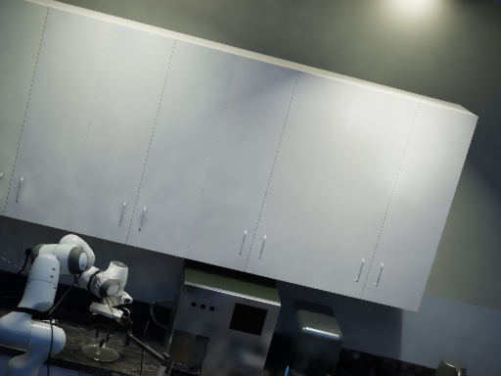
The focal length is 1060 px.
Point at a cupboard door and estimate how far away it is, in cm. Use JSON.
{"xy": [144, 76], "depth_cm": 443.0}
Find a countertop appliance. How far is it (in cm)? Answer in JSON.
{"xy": [312, 338], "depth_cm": 452.6}
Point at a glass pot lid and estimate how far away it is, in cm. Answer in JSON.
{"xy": [98, 351], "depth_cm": 449.5}
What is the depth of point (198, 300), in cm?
446.0
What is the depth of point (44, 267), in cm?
385.4
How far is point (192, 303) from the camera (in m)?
4.460
